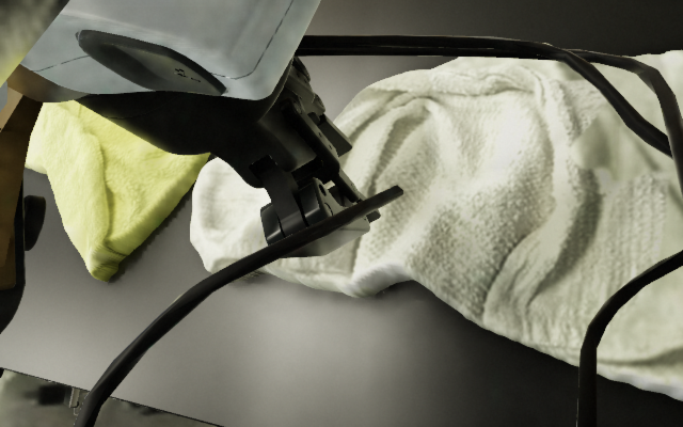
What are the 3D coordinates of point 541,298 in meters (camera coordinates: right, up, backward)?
(0.108, -0.046, -0.292)

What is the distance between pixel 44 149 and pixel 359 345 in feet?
1.19

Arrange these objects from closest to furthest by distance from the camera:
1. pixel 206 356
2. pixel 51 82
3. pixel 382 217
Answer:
1. pixel 51 82
2. pixel 382 217
3. pixel 206 356

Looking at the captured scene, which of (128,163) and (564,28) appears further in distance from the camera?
(128,163)

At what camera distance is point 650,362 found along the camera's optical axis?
0.25 meters

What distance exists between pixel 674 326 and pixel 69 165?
0.47 metres

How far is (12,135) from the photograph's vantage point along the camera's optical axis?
16.7 centimetres

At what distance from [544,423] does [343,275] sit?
138mm

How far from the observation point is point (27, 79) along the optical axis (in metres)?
0.14

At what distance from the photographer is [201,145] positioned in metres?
0.19

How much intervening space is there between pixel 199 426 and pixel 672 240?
1140mm

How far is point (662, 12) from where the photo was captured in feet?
1.08

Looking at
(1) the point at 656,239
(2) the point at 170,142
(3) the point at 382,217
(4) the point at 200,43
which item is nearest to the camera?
(4) the point at 200,43

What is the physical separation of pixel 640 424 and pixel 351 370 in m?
0.16

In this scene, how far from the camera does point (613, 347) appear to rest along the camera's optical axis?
26.3 cm

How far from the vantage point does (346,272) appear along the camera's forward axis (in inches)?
13.14

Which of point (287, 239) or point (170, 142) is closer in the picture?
point (287, 239)

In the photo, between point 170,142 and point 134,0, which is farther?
point 170,142

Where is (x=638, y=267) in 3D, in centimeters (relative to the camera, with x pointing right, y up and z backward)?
(15.3, -2.8, -27.9)

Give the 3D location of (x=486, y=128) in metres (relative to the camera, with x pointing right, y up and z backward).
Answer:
(0.085, 0.050, -0.319)

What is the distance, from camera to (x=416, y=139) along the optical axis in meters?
0.35

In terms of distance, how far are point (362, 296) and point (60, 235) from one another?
1.037ft

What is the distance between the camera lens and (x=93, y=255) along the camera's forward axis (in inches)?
17.32
